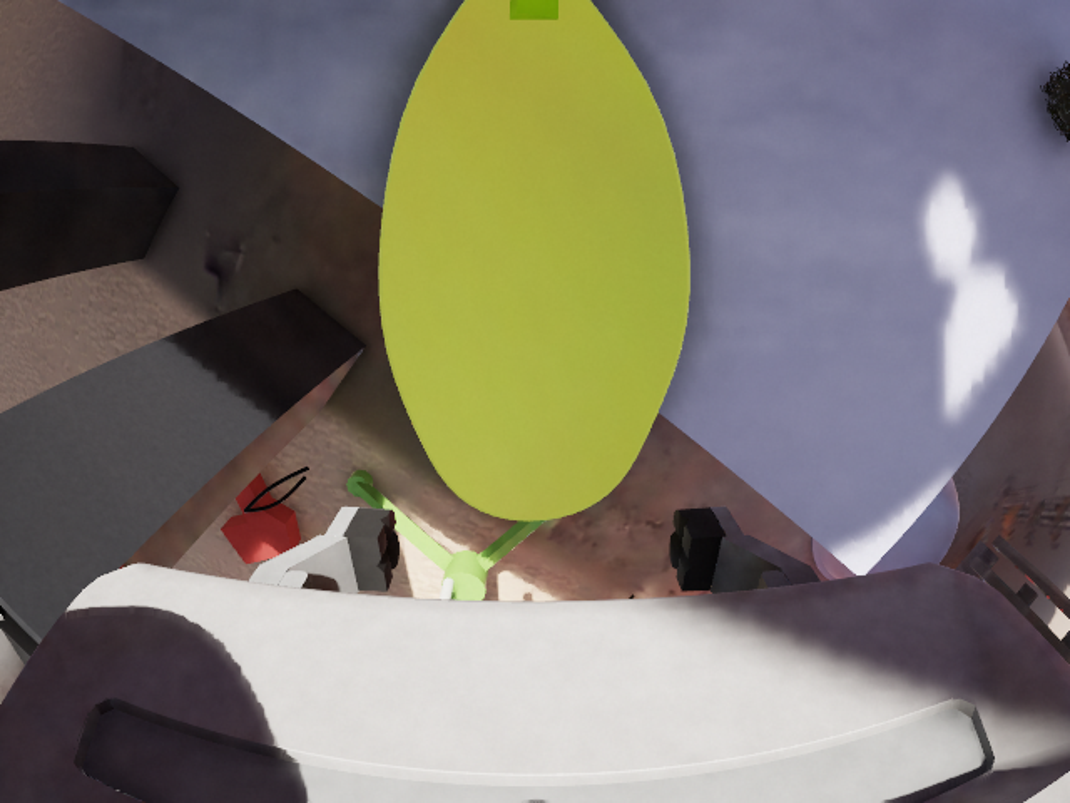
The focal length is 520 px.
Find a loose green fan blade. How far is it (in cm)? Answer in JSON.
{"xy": [540, 375], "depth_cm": 15.4}
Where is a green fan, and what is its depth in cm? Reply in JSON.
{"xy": [467, 577], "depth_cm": 71.5}
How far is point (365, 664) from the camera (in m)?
0.073
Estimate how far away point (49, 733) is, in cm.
4.4
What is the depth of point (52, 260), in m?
0.463
